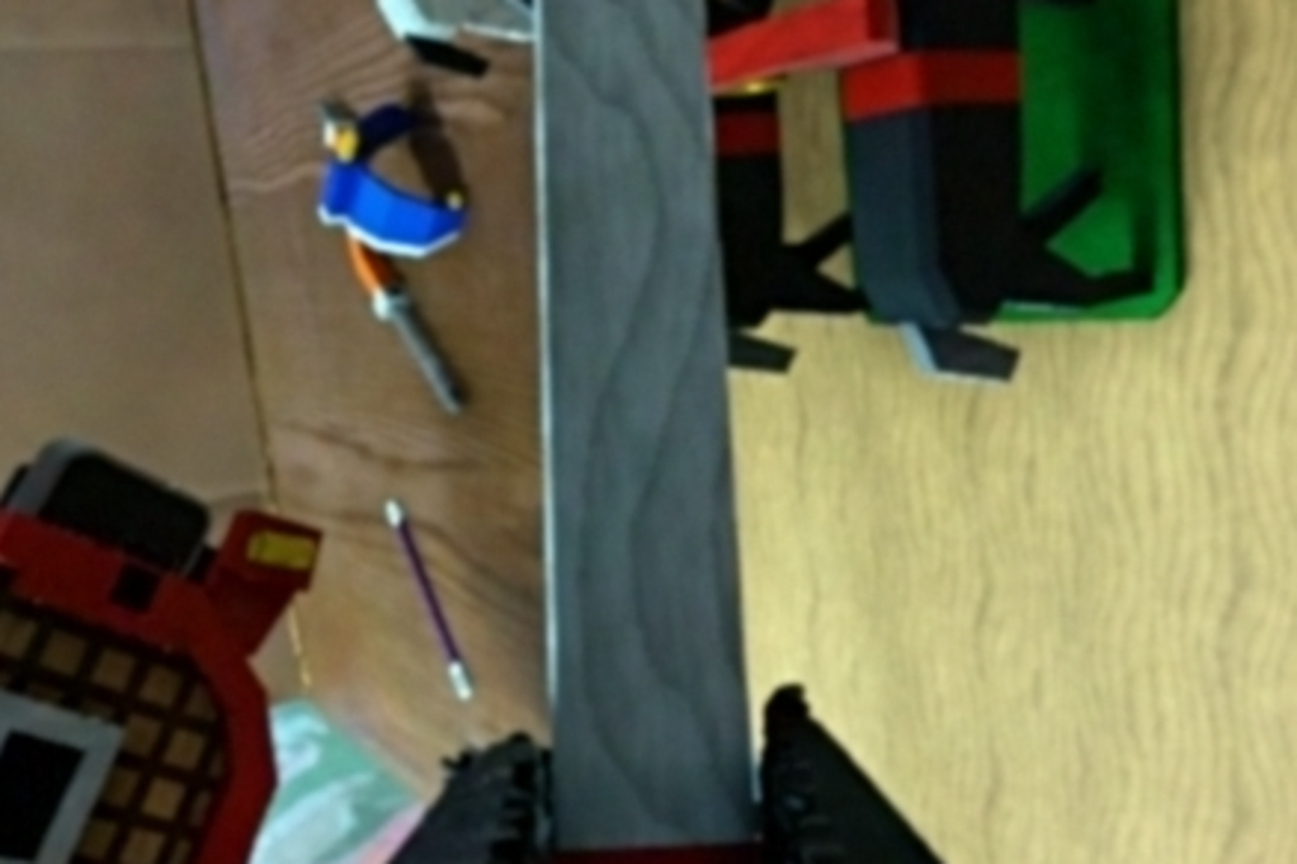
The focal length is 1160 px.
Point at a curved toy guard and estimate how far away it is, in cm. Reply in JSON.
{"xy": [414, 218], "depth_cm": 61.2}
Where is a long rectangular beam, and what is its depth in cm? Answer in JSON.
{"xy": [633, 577], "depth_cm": 9.5}
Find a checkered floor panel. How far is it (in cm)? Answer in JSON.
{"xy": [57, 711], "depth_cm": 18.4}
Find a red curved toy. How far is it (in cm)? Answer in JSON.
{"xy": [218, 619], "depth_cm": 20.9}
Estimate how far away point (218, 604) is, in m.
0.209
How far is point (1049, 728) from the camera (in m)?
0.349
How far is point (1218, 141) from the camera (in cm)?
27.3
